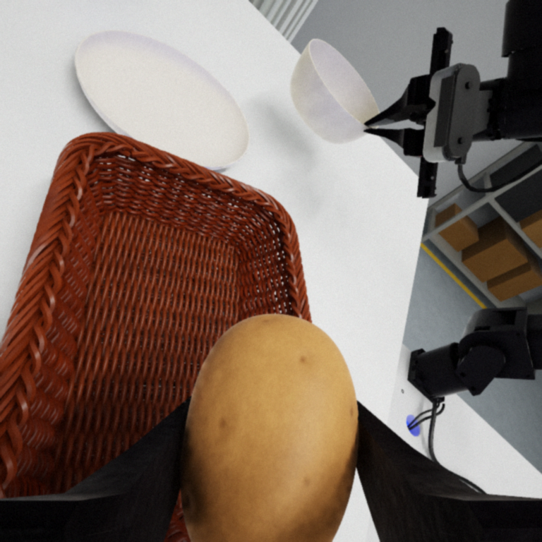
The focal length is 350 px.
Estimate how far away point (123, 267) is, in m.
0.288
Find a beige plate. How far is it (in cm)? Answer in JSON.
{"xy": [132, 80], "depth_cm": 41.3}
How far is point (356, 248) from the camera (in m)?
0.525
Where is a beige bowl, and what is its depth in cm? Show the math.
Pixel: (332, 102)
Endpoints: (299, 56), (360, 137)
Apparent size = √((360 − 299)² + (137 − 56)²) = 101 px
True size ≈ 12.6 cm
Depth = focal length × true size ÷ apparent size = 350 × 12.6 ÷ 101 = 43.7 cm
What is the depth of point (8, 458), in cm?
15.0
